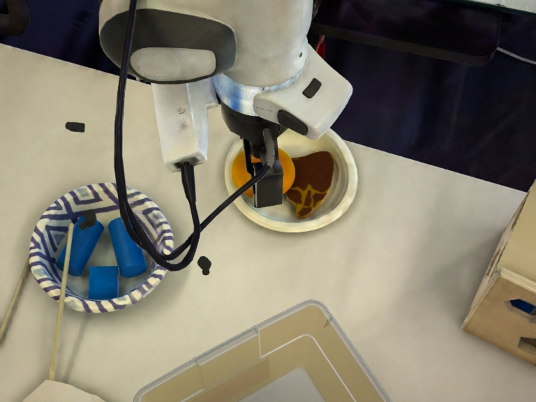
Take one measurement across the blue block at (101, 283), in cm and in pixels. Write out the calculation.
Actual size ≈ 3.2 cm
Edges: (88, 283), (119, 283)
Size in pixels = 119 − 88 = 31 px
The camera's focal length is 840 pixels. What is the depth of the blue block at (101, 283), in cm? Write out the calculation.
Distance from the camera = focal length × actual size ÷ size in pixels = 840 × 3.2 ÷ 31 = 86.7 cm
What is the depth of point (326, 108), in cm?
76.0
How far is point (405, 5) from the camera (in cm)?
92.7
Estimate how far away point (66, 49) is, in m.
2.007
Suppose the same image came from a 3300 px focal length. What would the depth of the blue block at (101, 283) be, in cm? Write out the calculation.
Distance from the camera = focal length × actual size ÷ size in pixels = 3300 × 3.2 ÷ 31 = 340.6 cm
